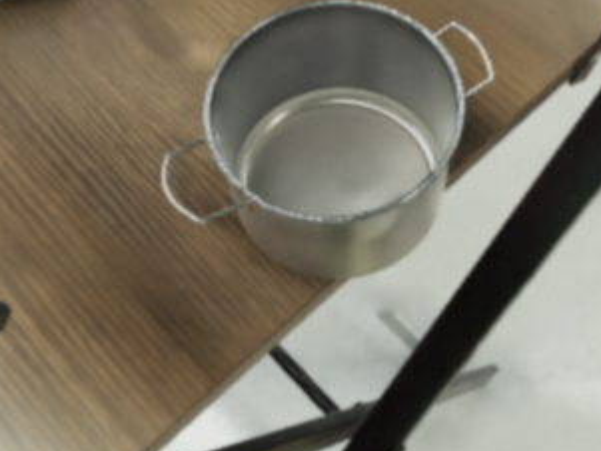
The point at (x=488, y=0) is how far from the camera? Roughly 44.2 cm
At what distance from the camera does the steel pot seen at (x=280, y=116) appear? Roughly 42.2 cm
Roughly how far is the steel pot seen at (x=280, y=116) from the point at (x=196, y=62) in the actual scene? Roughly 5.1 cm
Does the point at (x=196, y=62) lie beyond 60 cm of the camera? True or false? False
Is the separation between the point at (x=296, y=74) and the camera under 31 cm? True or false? False
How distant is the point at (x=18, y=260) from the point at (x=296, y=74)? Roughly 14.3 cm
